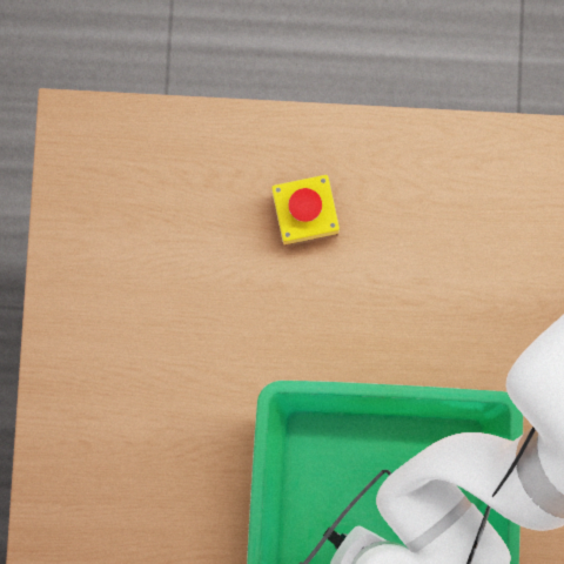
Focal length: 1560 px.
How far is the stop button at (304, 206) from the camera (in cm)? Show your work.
True span ≈ 7.7 cm
Edges: (299, 180), (312, 241)
Span in the image = sqrt((312 - 299)^2 + (241 - 180)^2) = 62 px
Distance from the camera = focal length * true span / span in the image = 1560 * 7.7 / 62 = 193.7 cm
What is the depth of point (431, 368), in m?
1.872
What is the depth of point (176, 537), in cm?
184.1
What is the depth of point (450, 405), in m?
1.769
